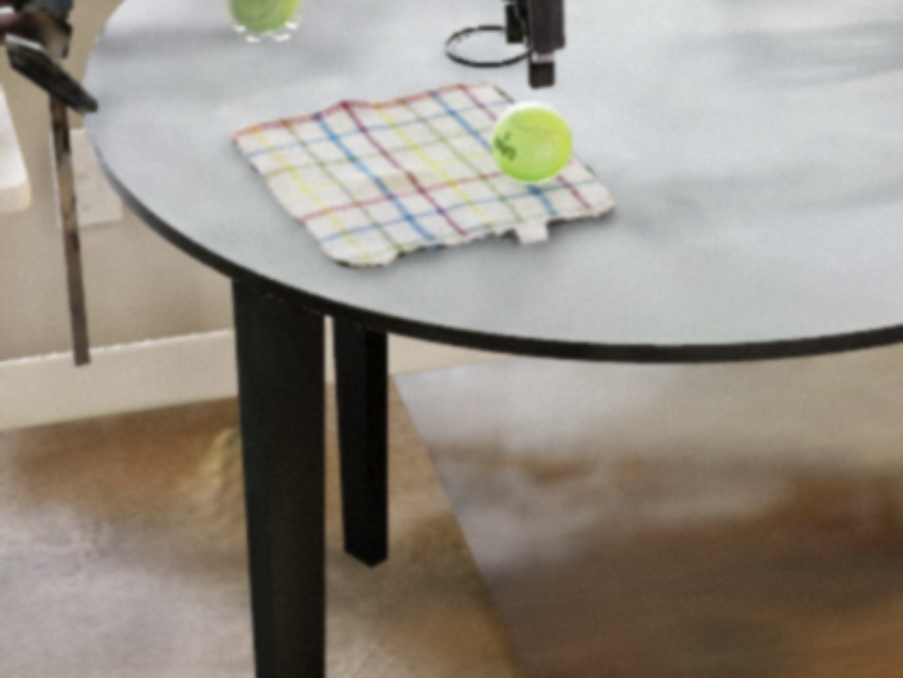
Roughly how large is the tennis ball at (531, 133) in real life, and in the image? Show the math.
Physical size ≈ 6.9 cm
Opposite edges: (531, 101), (531, 183)
Size in pixels = 183 - 101 = 82 px
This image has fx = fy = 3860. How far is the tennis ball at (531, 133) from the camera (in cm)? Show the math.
Distance = focal length * physical size / size in pixels = 3860 * 6.9 / 82 = 324.8 cm
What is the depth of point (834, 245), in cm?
317.8
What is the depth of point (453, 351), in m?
4.535
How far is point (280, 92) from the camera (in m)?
3.455
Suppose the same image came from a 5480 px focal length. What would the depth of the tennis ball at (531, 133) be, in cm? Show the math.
Distance = focal length * physical size / size in pixels = 5480 * 6.9 / 82 = 461.1 cm
